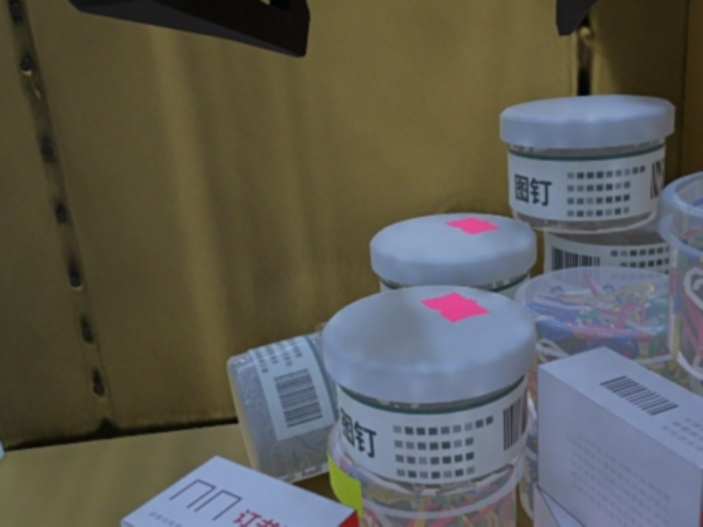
Operator: Can you tell how far the white-lidded tub at [578, 205] is from the camera (millimetres)?
Robot: 250 millimetres
Operator: How far is point [385, 412] from me, looking through this camera (millimetres)?
Robot: 192 millimetres
Operator: How far does the camera sit from point [613, 434] (millimetres)?
Robot: 164 millimetres
Operator: Distance of point [651, 375] from the lens (millimetres)?
Robot: 177 millimetres
Operator: Is distance camera to point [420, 316] smaller than 300 millimetres? True or false?
Robot: true
Operator: Which is closer to the camera if you compare point [651, 443] and point [256, 24]?
Robot: point [651, 443]
Operator: From the viewpoint of this shot, is point [394, 380] under 100 millimetres away? True or false?
Robot: false
Operator: What's the 3D distance the white-lidded tub at [578, 205] to point [651, 443] (millimetres)?
Robot: 112 millimetres
